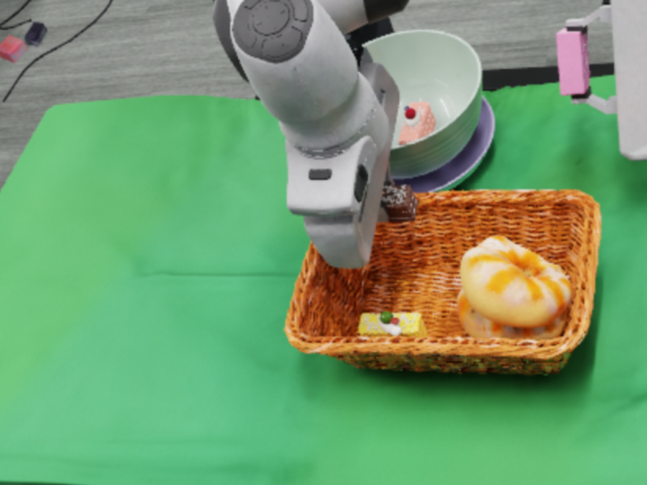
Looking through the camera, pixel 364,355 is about 1.13 meters away.
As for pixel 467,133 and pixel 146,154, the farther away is pixel 146,154.
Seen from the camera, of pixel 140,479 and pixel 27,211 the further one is pixel 27,211.
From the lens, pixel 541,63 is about 2.47 meters away.
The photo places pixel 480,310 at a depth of 1.09 meters.
